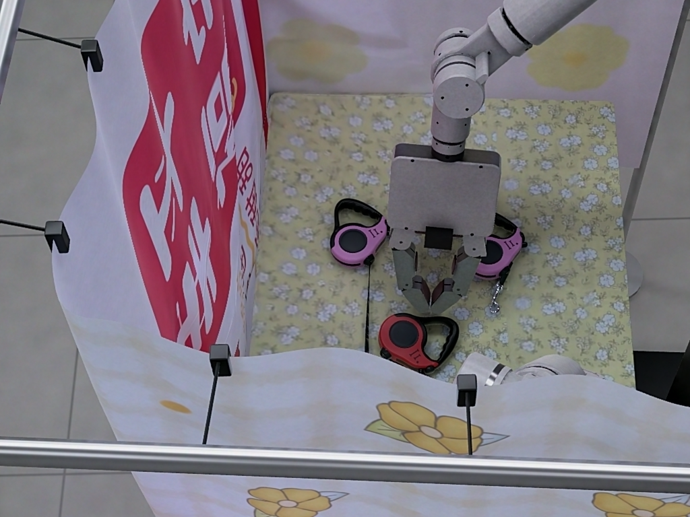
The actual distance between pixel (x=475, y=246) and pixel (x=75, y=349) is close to 130 cm.
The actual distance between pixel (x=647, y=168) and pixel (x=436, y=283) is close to 118 cm.
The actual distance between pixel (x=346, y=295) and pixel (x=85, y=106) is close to 140 cm.
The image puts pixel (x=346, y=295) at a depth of 215 cm.
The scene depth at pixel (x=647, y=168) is 316 cm.
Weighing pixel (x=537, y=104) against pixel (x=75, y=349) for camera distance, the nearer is pixel (x=537, y=104).
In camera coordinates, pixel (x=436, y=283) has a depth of 215 cm.
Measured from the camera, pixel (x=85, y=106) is 331 cm away.
